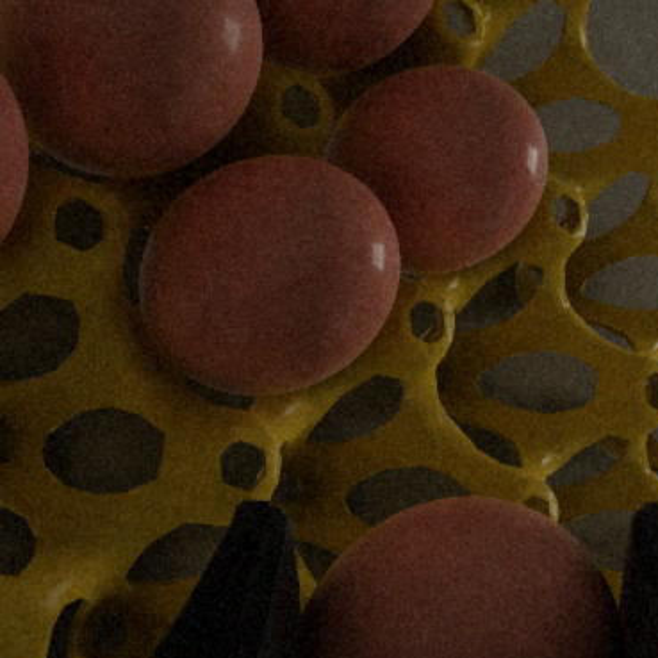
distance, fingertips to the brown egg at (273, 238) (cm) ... 6.6
